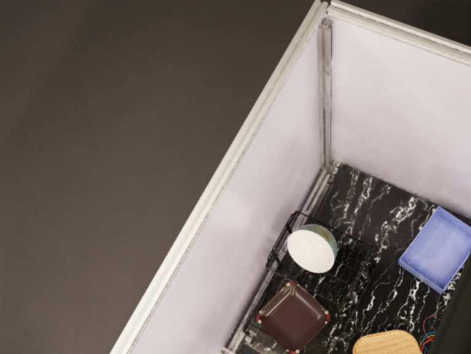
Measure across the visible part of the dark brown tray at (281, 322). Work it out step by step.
Real span ≈ 18.4 cm
Edge pixels: (272, 338), (313, 297)
Span in pixels = sqrt((313 - 272)^2 + (338 - 297)^2) = 58 px
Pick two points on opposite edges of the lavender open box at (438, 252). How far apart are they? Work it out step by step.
Real span ≈ 23.6 cm
Edge pixels: (419, 279), (462, 221)
Span in pixels = sqrt((462 - 419)^2 + (279 - 221)^2) = 72 px
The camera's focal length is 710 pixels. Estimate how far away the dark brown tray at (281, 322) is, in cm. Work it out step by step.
Depth = focal length * real span / span in pixels = 710 * 18.4 / 58 = 225.2 cm
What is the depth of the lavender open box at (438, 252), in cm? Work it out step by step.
Depth = focal length * real span / span in pixels = 710 * 23.6 / 72 = 232.7 cm
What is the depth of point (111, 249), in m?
3.281
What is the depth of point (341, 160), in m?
2.492
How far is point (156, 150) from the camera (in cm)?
341.9
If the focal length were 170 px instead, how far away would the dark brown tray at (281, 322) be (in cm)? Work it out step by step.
Depth = focal length * real span / span in pixels = 170 * 18.4 / 58 = 53.9 cm
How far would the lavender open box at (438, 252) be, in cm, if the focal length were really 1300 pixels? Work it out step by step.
Depth = focal length * real span / span in pixels = 1300 * 23.6 / 72 = 426.1 cm
